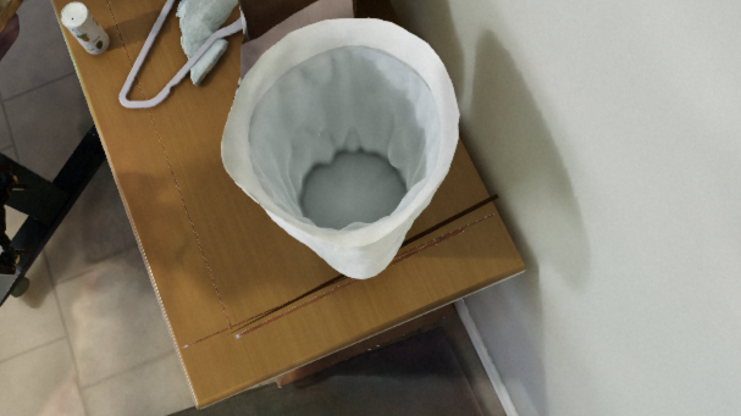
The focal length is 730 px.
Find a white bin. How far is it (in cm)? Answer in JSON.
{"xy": [371, 110], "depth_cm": 92.5}
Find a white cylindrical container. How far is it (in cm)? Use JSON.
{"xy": [79, 14], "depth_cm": 107.7}
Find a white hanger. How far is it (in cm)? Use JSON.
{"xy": [192, 62], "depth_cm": 112.6}
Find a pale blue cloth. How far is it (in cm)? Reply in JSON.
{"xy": [211, 11], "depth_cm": 112.7}
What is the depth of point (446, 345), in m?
1.820
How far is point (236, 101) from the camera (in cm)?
75.1
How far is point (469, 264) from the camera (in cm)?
100.9
